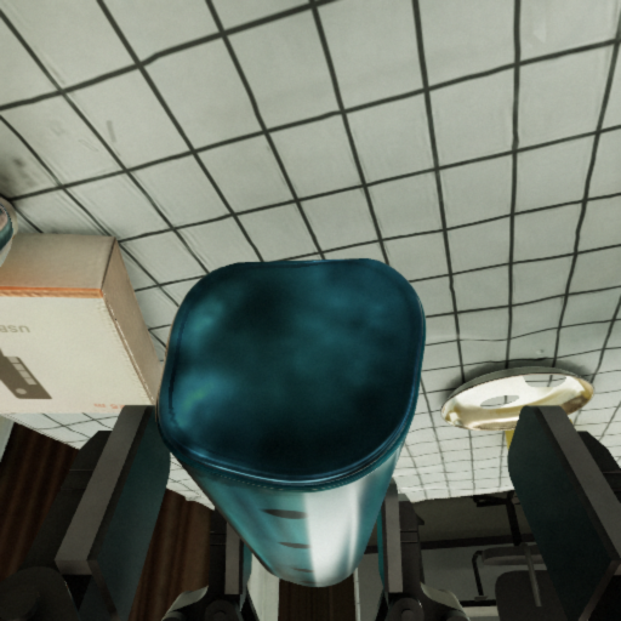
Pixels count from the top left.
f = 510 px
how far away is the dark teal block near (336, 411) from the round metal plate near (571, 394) 46.9 cm.
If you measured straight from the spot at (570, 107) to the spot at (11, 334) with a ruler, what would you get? 32.7 cm.
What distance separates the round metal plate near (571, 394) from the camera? 48.4 cm.
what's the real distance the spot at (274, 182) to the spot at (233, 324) 18.1 cm.
